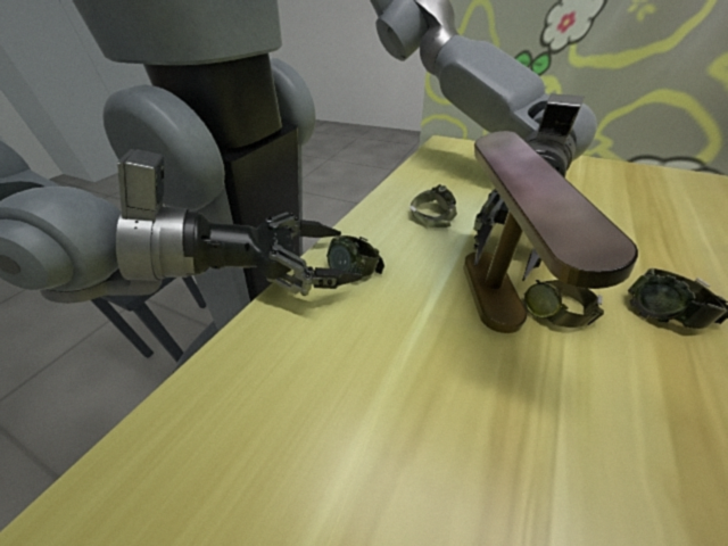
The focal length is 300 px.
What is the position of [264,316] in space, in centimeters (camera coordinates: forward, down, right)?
(35.0, 5.1, -11.7)

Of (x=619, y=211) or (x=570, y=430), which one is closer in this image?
(x=570, y=430)

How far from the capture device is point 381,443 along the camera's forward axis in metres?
0.246

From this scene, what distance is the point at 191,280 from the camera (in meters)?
1.259

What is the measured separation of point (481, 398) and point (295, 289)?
0.703 ft

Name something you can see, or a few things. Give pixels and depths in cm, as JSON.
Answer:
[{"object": "dark digital watch", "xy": [370, 261], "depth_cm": 37.4}, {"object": "watch stand", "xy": [534, 189], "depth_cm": 25.5}]

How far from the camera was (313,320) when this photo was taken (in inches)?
13.53

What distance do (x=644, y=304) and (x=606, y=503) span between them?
22.0 cm

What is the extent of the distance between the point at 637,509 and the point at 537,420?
7.5 cm

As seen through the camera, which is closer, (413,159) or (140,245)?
(140,245)

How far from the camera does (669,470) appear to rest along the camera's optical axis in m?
0.226

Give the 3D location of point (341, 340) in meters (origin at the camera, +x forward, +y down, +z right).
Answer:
(0.322, 0.073, -0.024)

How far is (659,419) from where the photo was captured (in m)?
0.254

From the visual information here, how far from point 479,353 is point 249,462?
0.759ft

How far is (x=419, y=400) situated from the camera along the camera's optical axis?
0.271 metres

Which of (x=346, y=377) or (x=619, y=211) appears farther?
(x=619, y=211)

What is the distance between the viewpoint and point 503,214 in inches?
15.07

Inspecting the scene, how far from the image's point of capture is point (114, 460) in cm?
24.3
